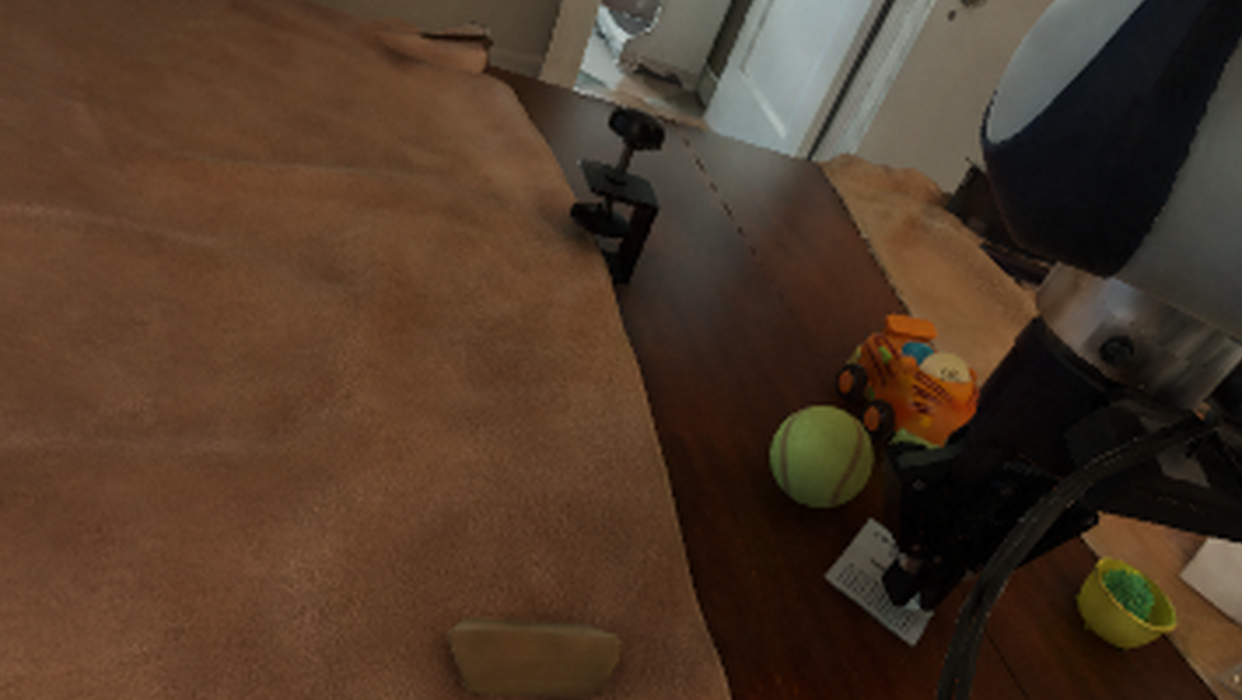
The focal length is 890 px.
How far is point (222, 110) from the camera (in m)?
0.64
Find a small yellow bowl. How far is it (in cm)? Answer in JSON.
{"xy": [1096, 593], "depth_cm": 57.8}
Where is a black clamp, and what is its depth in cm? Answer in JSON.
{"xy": [614, 190], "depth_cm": 64.1}
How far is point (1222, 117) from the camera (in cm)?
23.4
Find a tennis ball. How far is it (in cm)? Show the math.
Location: (823, 470)
Endpoints: (770, 456), (874, 456)
Size in the image = 874 - 770 = 104 px
Actual size ≈ 6.3 cm
Depth = focal length × actual size / size in the image = 890 × 6.3 / 104 = 53.9 cm
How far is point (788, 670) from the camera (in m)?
0.46
